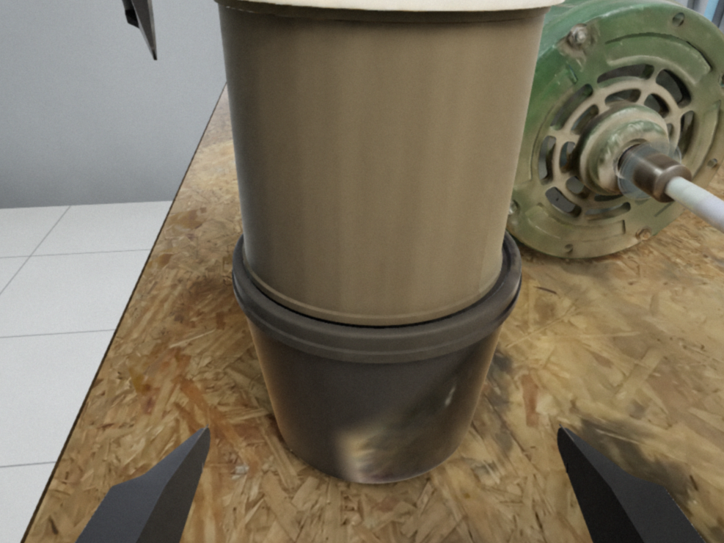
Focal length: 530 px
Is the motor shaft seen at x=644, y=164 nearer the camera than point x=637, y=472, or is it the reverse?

Point x=637, y=472.

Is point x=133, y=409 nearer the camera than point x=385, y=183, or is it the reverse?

Point x=385, y=183.

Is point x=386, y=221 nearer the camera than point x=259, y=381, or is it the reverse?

Point x=386, y=221.

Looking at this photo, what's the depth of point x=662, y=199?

~11.3 inches.

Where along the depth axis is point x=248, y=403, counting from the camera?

~10.8 inches.

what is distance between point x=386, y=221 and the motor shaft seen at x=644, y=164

~8.2 inches.

